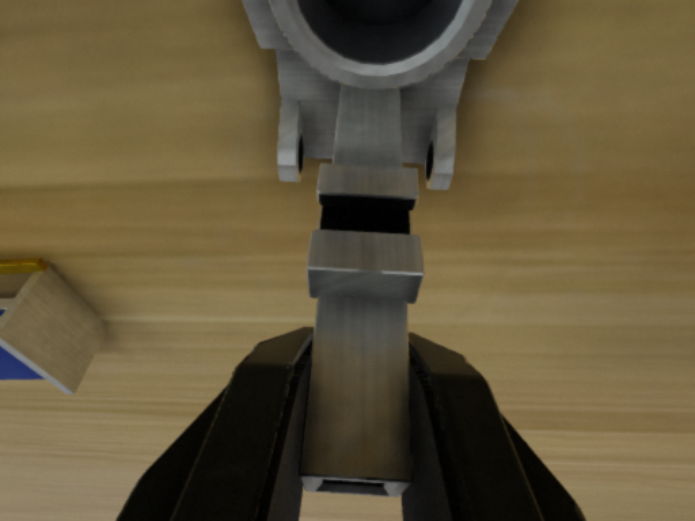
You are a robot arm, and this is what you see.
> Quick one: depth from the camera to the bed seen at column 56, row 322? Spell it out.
One hundred ninety-five millimetres.
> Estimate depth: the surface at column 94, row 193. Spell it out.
One hundred sixty millimetres.
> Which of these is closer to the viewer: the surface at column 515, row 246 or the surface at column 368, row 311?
The surface at column 368, row 311.
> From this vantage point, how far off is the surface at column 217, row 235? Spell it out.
One hundred seventy-three millimetres.
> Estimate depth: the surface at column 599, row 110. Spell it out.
One hundred twenty-six millimetres.
